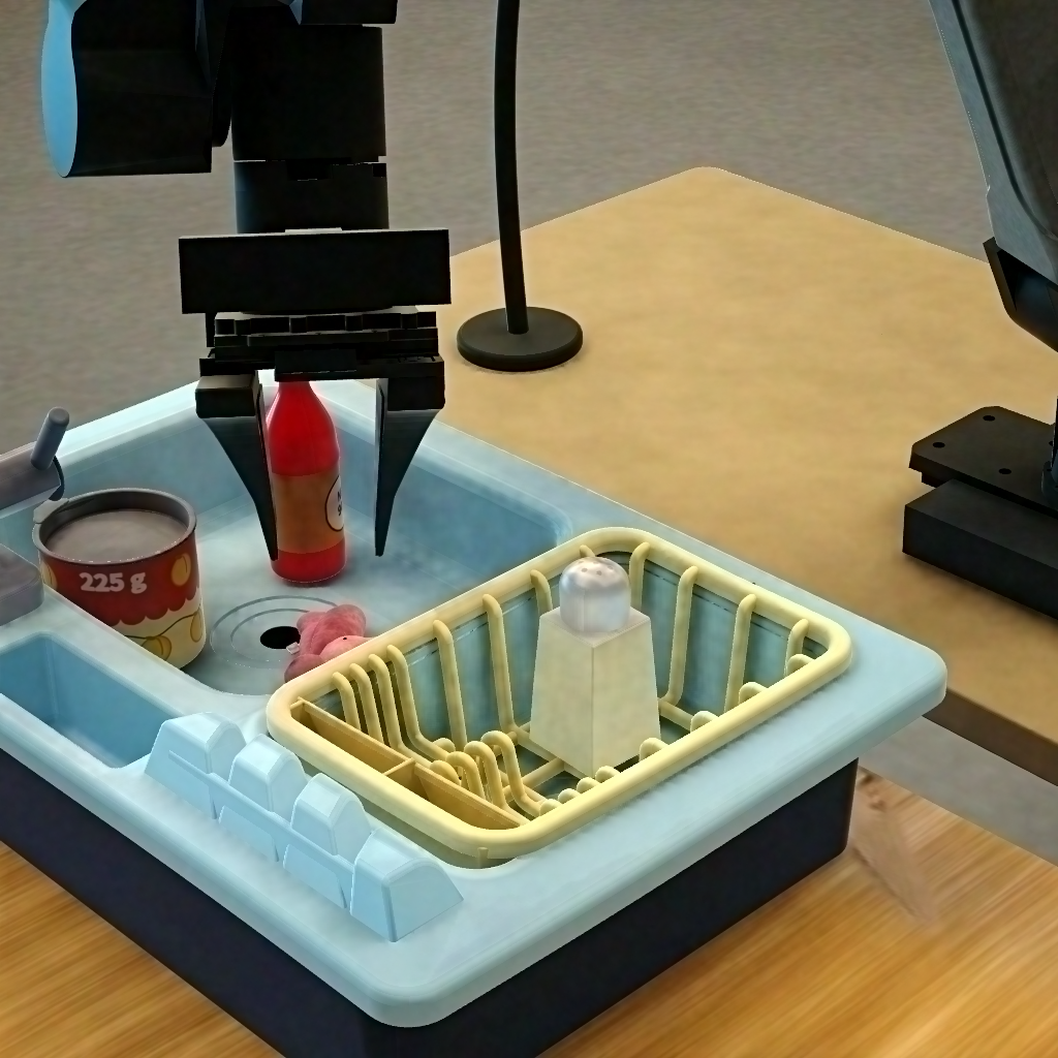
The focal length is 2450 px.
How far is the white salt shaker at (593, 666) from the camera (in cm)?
91.9
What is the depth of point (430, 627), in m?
0.90
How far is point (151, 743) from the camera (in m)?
0.89
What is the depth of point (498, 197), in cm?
134.7
